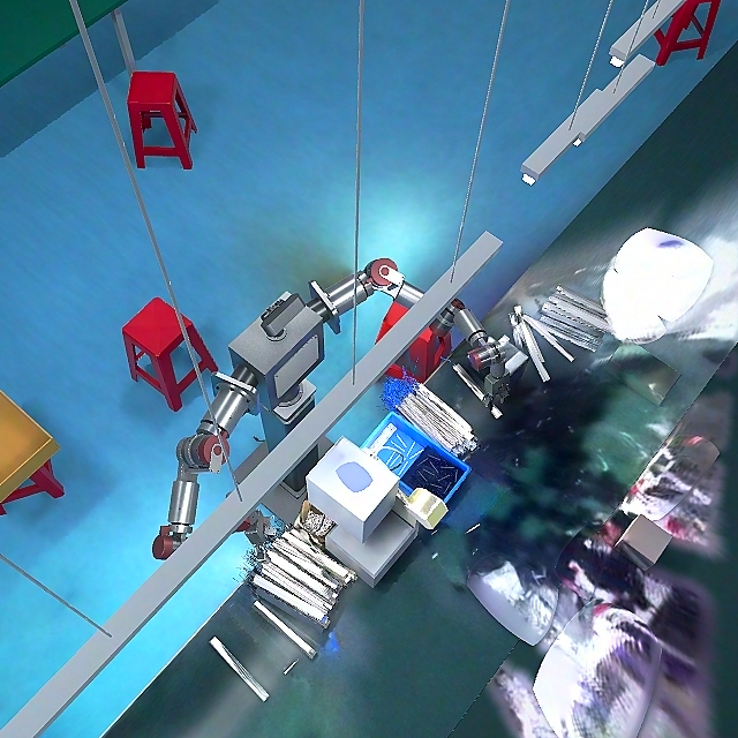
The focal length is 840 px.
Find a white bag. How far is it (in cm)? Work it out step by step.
Pixel: (619, 300)
Opposite edges: (600, 287), (650, 342)
Size in the image = √((650 - 600)² + (342 - 287)²) = 74 px
True size ≈ 30.1 cm
Distance = focal length · true size / size in the image = 840 · 30.1 / 74 = 341.7 cm
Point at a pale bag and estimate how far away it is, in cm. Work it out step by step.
Pixel: (586, 678)
Opposite edges: (545, 657), (652, 692)
Size in the image = √((652 - 545)² + (692 - 657)²) = 113 px
True size ≈ 35.5 cm
Distance = focal length · true size / size in the image = 840 · 35.5 / 113 = 263.9 cm
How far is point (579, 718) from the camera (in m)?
2.661
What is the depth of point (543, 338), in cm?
334.1
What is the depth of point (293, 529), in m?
2.932
